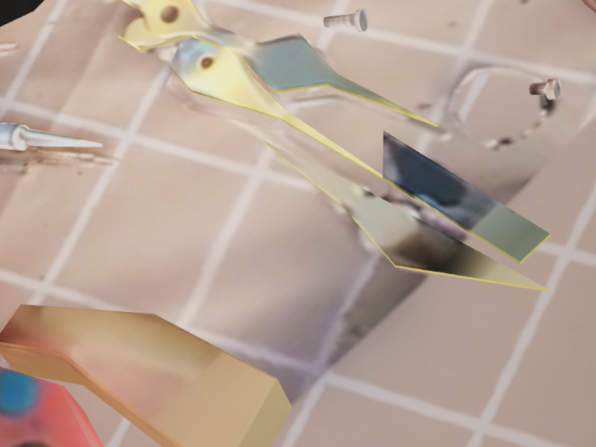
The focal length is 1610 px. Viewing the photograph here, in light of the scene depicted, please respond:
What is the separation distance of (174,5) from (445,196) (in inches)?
4.01

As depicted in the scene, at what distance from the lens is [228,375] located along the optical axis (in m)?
0.378

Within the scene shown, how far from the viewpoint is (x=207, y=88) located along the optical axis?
17.32 inches

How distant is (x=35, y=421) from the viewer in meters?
0.379

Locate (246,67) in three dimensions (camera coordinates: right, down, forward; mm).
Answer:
(-14, -43, 440)

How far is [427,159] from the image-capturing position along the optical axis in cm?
41.3

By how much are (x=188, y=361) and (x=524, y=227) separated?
9.0 centimetres

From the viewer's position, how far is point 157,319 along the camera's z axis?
389mm

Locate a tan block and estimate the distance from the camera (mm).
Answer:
[50, 342], 392 mm

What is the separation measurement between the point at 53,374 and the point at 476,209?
114mm

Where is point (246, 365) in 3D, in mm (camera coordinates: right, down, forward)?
(-12, 33, 378)

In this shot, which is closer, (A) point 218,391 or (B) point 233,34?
(A) point 218,391

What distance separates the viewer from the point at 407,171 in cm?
41.2

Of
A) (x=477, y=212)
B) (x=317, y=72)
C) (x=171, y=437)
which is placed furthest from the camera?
(x=317, y=72)

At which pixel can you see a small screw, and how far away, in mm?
[334, 22], 439 mm

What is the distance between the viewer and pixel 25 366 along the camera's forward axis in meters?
0.405

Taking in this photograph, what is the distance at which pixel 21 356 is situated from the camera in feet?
1.308

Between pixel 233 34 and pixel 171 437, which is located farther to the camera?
pixel 233 34

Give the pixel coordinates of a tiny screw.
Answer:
(553, 88)

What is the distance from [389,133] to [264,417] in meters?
0.087
